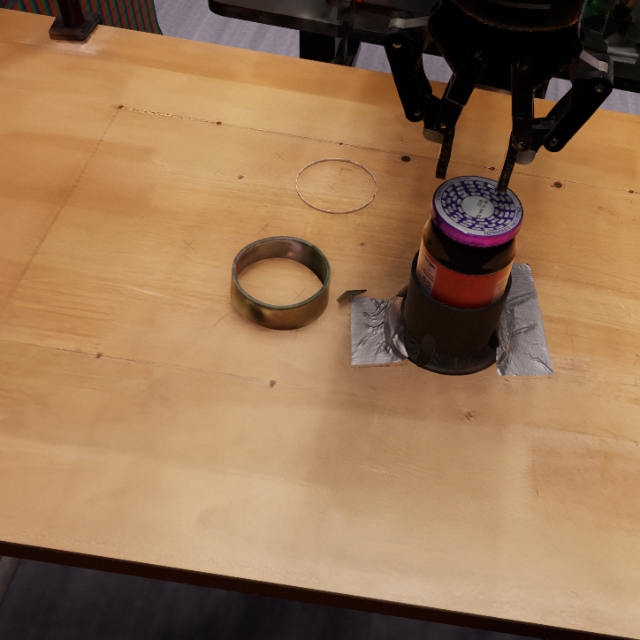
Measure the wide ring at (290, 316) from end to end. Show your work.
True size: about 7.9 cm
Edges: (230, 279), (329, 286)
Size in the image = sqrt((329 - 230)^2 + (286 - 279)^2) = 99 px
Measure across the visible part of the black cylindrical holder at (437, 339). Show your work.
True size: about 16.5 cm
Edges: (351, 303), (542, 324)
Size in the image = sqrt((542 - 351)^2 + (324 - 303)^2) = 192 px
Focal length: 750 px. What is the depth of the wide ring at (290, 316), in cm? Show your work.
Distance = focal length * true size / size in the image = 750 * 7.9 / 99 = 59.8 cm
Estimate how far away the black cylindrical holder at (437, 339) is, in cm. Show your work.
Distance = focal length * true size / size in the image = 750 * 16.5 / 192 = 64.5 cm
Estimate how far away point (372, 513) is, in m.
0.522
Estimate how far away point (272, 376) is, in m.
0.585
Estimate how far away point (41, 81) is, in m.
0.787
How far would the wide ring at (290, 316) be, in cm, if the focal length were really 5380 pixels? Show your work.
Distance = focal length * true size / size in the image = 5380 * 7.9 / 99 = 429.3 cm
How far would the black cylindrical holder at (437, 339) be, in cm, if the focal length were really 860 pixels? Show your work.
Distance = focal length * true size / size in the image = 860 * 16.5 / 192 = 73.9 cm
